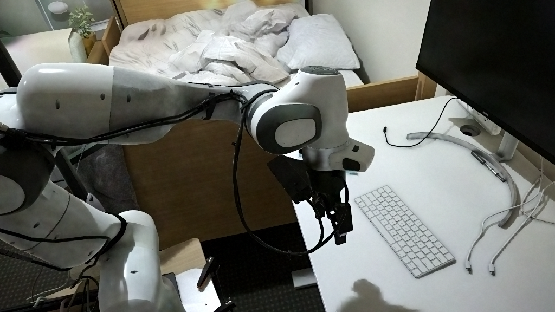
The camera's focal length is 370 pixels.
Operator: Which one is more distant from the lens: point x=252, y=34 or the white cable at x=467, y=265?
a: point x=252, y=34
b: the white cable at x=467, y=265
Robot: a
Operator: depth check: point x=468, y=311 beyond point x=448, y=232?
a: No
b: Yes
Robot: a
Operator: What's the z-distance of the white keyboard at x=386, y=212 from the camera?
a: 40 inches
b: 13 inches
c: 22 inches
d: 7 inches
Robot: a
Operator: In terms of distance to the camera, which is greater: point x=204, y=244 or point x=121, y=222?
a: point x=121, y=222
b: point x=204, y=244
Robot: b
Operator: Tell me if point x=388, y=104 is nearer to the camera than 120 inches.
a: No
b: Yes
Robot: b
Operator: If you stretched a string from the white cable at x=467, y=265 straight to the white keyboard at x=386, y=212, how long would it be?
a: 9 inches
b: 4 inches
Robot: a
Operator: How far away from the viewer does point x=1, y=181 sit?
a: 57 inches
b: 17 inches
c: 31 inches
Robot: b
